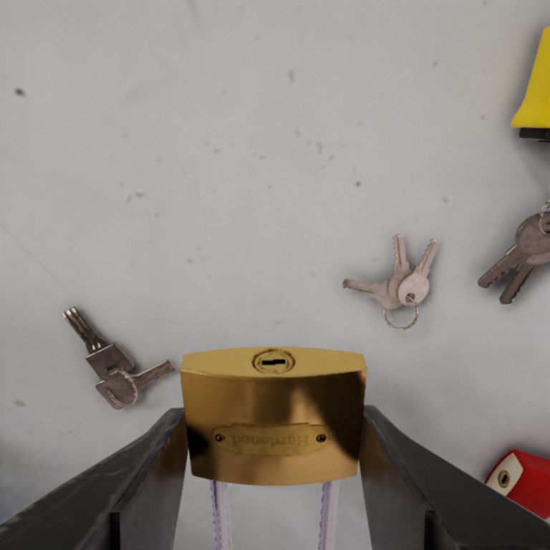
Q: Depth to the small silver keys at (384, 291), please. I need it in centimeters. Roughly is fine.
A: It's roughly 20 cm from the lens.
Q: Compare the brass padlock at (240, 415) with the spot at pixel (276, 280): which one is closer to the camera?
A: The nearer one is the brass padlock at (240, 415).
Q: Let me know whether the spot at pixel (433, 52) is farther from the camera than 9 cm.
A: Yes
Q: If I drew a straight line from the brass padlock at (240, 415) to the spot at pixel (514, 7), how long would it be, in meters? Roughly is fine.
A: Looks like 0.17 m.
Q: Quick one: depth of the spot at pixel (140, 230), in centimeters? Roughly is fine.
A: Its depth is about 19 cm.
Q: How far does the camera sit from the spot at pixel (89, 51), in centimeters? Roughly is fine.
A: Depth: 16 cm.
